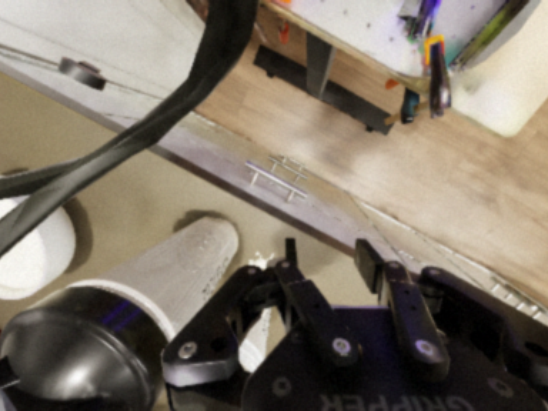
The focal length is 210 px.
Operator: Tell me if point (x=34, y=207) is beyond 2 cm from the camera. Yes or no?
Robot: Yes.
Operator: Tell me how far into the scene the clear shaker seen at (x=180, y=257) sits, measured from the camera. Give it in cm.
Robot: 19.2
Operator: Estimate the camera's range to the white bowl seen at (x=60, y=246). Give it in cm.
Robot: 29.4
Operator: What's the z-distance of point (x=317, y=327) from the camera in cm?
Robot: 7.0
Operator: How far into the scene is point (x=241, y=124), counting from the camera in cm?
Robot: 117.2
